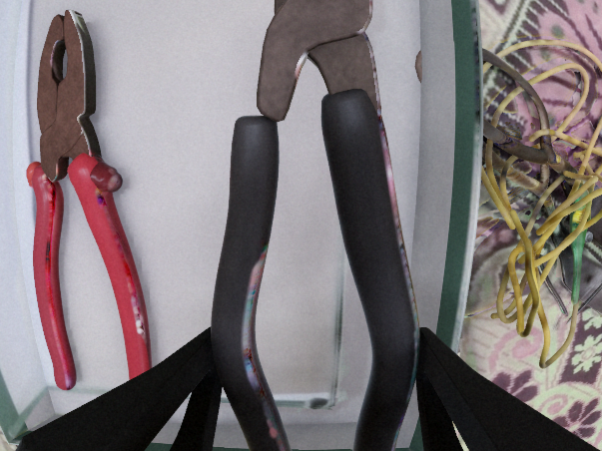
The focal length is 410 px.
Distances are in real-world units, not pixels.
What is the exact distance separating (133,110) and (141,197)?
0.043 meters

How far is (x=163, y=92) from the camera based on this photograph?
183mm

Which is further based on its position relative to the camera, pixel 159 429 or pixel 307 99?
pixel 307 99

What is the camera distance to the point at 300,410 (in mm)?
218

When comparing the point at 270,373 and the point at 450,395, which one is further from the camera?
the point at 270,373

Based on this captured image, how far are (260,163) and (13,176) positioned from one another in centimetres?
17.8

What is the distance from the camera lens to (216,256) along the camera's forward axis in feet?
0.655

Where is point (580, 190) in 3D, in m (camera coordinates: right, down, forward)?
(0.126, -0.018, 0.153)

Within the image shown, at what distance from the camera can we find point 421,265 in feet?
0.623

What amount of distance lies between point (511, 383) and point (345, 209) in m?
0.200

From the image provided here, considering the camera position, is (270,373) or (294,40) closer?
(294,40)

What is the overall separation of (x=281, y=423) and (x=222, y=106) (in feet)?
0.460

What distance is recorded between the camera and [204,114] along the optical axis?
186 mm

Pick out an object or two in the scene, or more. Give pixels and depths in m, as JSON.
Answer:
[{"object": "red handled pliers", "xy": [90, 176], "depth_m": 0.171}, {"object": "black handled pliers", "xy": [358, 157], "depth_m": 0.094}]

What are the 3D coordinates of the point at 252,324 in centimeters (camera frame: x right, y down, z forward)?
(-1.4, 2.8, 11.3)

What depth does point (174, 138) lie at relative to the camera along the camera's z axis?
0.188 metres

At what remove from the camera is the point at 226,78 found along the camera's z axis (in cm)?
18.3

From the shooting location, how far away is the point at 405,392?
4.59 inches
